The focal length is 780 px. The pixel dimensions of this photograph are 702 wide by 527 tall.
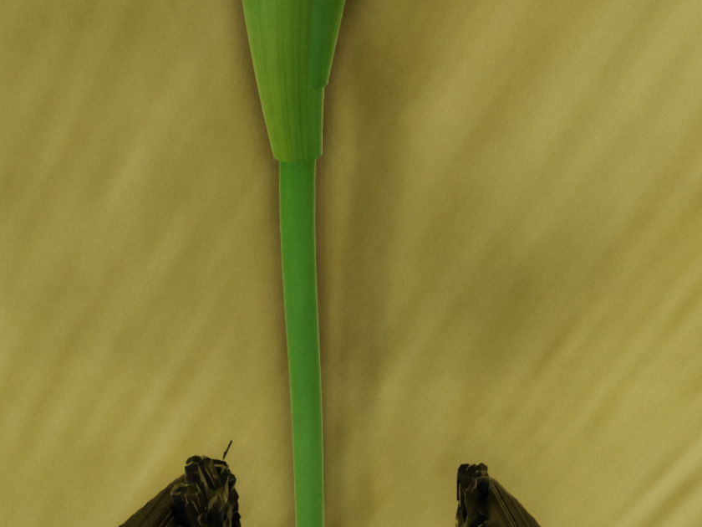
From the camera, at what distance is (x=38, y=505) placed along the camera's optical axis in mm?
141

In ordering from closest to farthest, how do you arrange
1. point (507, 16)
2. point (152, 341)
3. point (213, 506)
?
point (213, 506), point (507, 16), point (152, 341)

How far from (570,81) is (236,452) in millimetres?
82

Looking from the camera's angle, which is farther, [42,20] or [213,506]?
[42,20]

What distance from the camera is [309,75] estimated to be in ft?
0.32

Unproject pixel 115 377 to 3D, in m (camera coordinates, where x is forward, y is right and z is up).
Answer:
(0.130, -0.039, -0.019)

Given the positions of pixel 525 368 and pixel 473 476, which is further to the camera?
pixel 525 368

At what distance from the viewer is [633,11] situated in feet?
0.35

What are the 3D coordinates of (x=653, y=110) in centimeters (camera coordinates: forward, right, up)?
(11.2, 4.3, 2.2)

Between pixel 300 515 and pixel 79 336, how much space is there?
4.7cm

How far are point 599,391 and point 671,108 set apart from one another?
47 mm

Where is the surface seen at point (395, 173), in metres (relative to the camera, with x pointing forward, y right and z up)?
(0.116, 0.007, 0.013)

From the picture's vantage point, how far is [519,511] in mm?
82

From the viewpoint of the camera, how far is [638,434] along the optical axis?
0.13 meters

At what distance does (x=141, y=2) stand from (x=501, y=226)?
0.06 m

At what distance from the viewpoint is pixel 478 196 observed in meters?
0.12

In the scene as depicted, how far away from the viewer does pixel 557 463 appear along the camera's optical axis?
13.6cm

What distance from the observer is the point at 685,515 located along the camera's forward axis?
0.14m

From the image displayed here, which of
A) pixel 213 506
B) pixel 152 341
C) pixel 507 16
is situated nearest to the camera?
pixel 213 506

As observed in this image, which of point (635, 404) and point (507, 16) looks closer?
point (507, 16)

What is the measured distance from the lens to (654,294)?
0.12m

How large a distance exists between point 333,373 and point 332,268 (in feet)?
0.06

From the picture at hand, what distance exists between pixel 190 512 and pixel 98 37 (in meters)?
0.07
